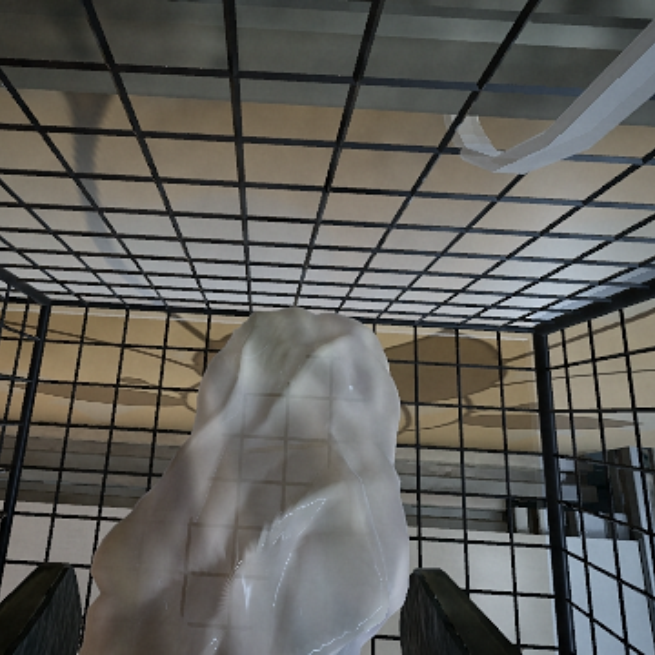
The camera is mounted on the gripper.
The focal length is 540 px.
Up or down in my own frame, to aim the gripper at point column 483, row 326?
up
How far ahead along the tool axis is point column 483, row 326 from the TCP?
about 5 cm
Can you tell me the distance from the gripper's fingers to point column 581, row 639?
about 41 cm
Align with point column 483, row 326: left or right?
right
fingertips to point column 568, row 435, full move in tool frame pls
right 23 cm, down 17 cm, forward 25 cm
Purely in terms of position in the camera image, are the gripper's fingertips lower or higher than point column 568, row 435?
lower
